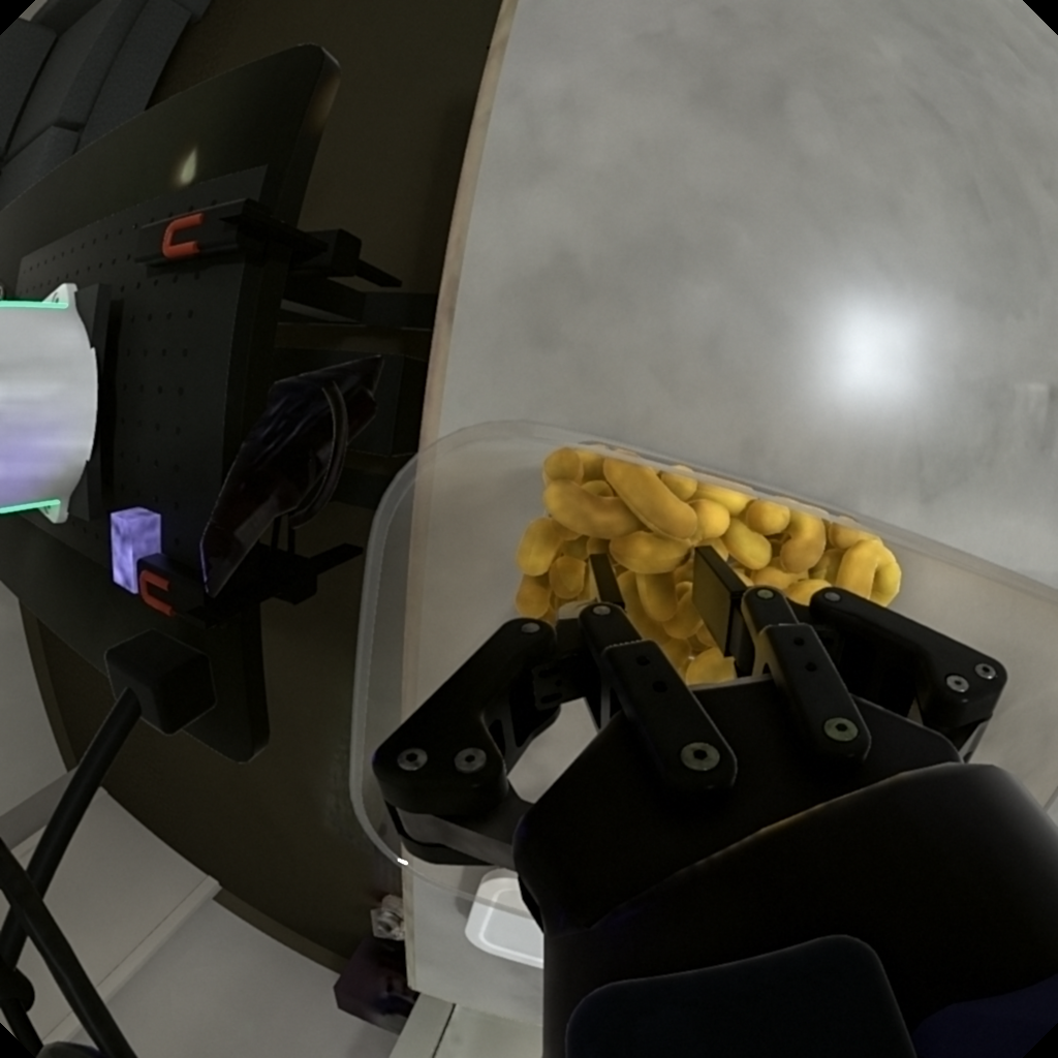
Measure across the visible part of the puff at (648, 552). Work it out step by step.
Real size ~ 2.8 cm
Opposite edges: (610, 552), (691, 552)
Size in the image = 691 - 610 = 81 px
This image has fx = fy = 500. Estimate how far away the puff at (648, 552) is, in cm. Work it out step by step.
Distance = focal length * real size / size in the image = 500 * 2.8 / 81 = 17.3 cm
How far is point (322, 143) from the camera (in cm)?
93.6
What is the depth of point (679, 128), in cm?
17.2
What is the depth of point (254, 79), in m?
0.218
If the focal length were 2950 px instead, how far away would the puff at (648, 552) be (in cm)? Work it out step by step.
Distance = focal length * real size / size in the image = 2950 * 2.8 / 81 = 102.0 cm
